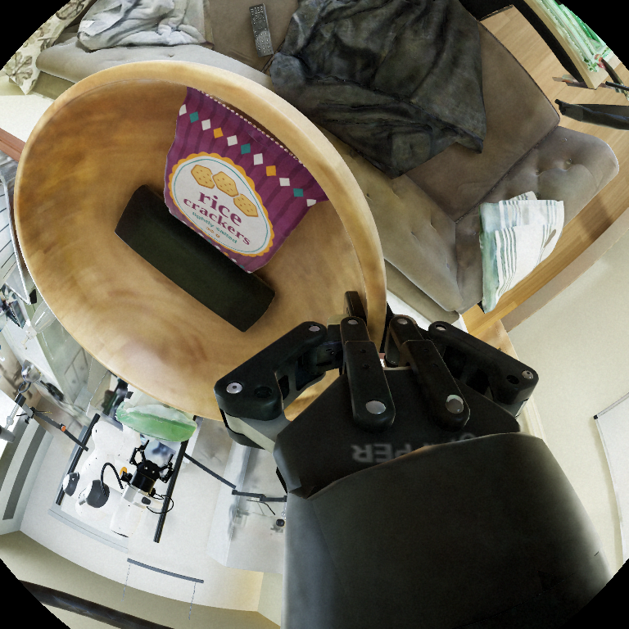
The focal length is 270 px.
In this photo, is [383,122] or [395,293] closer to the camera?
[383,122]

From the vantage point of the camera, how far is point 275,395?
0.273 feet

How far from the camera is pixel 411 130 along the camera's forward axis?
549 millimetres

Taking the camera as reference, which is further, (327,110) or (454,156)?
(454,156)

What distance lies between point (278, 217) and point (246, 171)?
2.8cm

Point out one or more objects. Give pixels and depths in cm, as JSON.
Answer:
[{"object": "striped towel", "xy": [504, 259], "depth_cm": 59.9}, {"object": "packet", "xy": [205, 154], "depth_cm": 11.1}, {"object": "remote", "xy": [260, 38], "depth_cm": 47.7}]

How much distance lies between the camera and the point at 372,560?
2.8 centimetres

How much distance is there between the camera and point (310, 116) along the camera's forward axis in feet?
1.911

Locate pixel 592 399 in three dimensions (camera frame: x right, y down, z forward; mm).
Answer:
(1451, 442, 849)

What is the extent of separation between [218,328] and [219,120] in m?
0.216

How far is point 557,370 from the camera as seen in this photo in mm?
1126

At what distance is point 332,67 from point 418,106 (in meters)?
0.254

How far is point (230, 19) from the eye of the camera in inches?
17.30

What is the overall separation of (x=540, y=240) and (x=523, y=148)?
1.135ft

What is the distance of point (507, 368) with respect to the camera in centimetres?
9.2

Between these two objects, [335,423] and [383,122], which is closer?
[335,423]

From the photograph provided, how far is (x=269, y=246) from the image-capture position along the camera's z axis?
0.160 meters

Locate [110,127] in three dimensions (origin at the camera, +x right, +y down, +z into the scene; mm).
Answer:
(-137, -126, 117)
